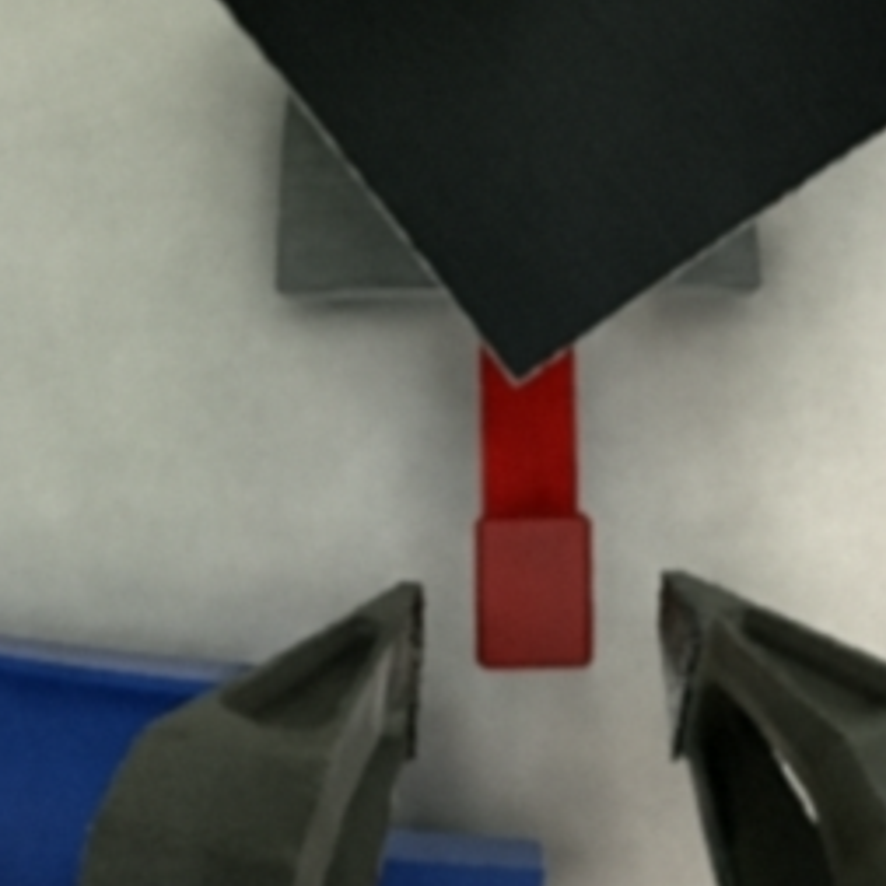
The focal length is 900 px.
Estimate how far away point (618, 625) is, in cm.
18.9
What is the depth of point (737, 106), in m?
0.092
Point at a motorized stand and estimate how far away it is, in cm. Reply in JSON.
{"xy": [537, 614], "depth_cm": 13.3}
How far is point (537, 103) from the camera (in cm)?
9.2
